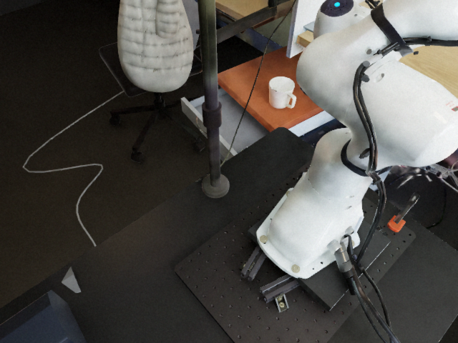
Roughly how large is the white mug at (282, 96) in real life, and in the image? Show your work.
Actual size ~ 12.0 cm
Opposite edges: (282, 76), (282, 108)
Apparent size = 108 - 76 = 32 px
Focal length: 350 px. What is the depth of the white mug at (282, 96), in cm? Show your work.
Distance from the camera = focal length * actual size / apparent size = 350 * 12.0 / 32 = 131.2 cm
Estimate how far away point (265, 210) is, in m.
0.81
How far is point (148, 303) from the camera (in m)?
0.69
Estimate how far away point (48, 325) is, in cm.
53.8
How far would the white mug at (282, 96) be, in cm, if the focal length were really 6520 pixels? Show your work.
Distance from the camera = focal length * actual size / apparent size = 6520 * 12.0 / 32 = 2445.0 cm
